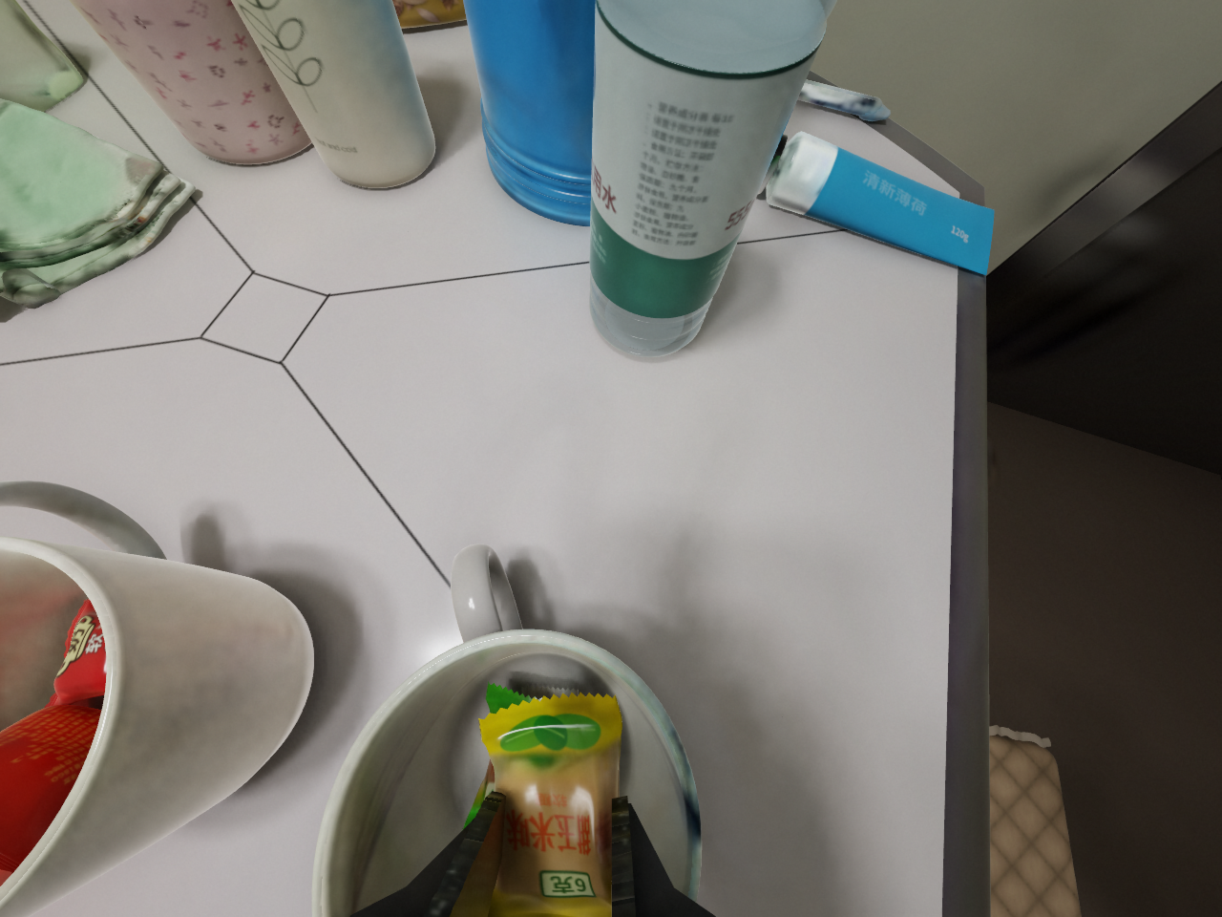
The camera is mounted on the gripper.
The blue squeeze tube near (865, 202) length?
[A] 140 mm
[B] 73 mm
A
Can you tell whether the blue squeeze tube near (865, 202) is broader than 60 mm?
[A] No
[B] Yes
A
